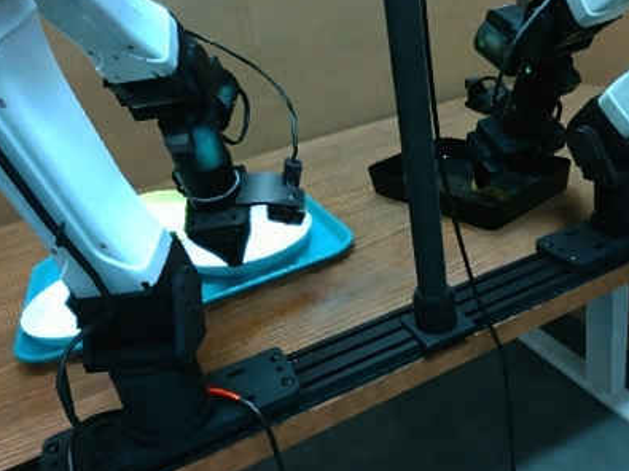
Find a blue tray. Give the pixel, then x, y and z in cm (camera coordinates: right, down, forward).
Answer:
(316, 253), at (0.4, 2.3, 71.4)

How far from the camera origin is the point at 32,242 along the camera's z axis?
97.2 cm

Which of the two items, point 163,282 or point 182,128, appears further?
point 182,128

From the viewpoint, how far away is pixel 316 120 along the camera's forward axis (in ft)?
4.02

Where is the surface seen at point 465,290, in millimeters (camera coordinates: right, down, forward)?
(157, 56, 544)

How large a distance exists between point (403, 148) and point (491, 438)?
3.554 ft

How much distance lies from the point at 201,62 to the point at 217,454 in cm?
33.4

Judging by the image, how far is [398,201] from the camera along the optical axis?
2.677 ft

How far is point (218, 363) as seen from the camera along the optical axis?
0.55 meters

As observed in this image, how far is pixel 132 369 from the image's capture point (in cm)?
41.4

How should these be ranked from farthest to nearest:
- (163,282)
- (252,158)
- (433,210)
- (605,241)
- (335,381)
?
(252,158) → (605,241) → (335,381) → (433,210) → (163,282)

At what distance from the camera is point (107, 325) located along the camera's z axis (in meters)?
0.41

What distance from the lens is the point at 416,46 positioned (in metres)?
0.38

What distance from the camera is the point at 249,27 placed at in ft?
3.63

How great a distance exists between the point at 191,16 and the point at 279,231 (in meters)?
0.54

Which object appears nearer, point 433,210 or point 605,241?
point 433,210

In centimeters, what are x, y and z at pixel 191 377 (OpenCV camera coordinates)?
(-9.2, 10.8, 42.7)

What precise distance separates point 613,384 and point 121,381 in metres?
1.23
